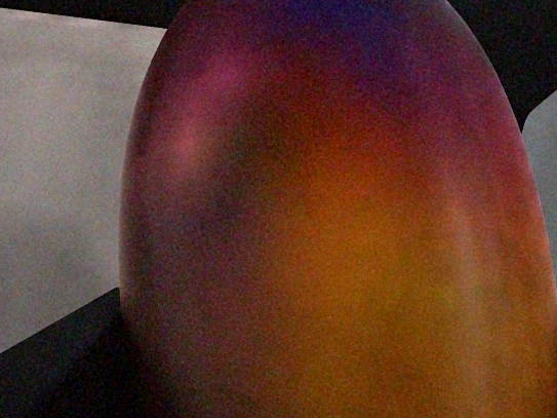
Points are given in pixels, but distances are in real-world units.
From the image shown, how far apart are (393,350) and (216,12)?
0.052m

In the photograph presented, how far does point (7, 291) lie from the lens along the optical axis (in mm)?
192

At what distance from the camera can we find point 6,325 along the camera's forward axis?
0.189 metres

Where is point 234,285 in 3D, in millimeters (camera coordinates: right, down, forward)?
(-5, 9, 82)

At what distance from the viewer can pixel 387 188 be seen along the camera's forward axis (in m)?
0.085

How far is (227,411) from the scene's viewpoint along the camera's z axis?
0.078 metres

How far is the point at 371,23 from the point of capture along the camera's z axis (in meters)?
0.095

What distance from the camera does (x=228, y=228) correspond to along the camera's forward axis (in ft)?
0.276

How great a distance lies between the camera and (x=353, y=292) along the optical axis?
0.265 ft

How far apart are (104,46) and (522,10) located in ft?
0.576

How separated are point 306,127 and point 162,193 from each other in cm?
2.0

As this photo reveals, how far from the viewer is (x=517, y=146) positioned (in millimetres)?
97

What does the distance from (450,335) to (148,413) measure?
37 millimetres

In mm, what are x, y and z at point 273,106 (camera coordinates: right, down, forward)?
(-1, -13, 90)

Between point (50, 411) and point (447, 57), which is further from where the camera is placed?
point (447, 57)

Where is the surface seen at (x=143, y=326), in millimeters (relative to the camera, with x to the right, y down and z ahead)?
(-16, 14, 86)

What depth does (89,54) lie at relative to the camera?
22.2cm

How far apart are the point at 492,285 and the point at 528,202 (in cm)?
1.6
